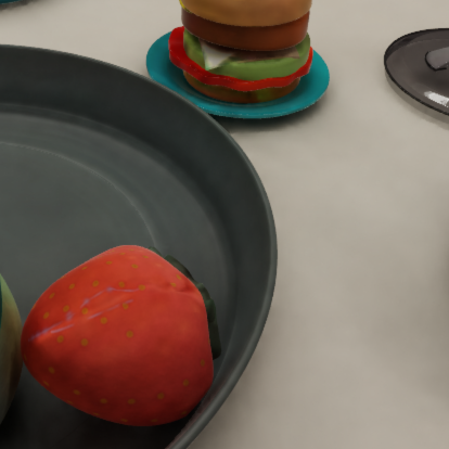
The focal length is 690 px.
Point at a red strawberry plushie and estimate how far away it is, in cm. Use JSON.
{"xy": [128, 302], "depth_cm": 18.0}
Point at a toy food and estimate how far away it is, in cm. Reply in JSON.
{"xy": [297, 28], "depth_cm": 34.1}
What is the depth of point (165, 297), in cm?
18.5
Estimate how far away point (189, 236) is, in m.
0.27
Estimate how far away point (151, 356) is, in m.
0.18
